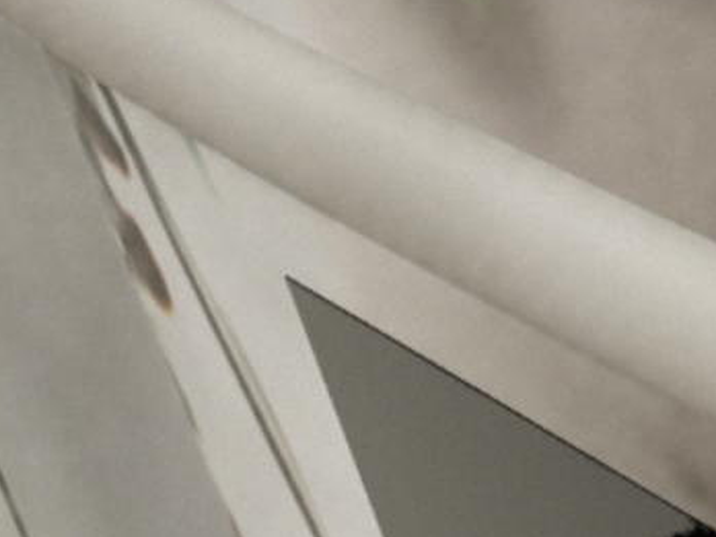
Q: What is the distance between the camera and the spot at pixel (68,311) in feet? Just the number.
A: 4.6
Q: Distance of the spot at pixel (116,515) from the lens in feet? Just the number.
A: 4.8
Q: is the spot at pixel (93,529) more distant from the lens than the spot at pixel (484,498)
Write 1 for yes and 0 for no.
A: 1
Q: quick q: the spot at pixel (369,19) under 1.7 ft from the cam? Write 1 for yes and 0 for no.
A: 0
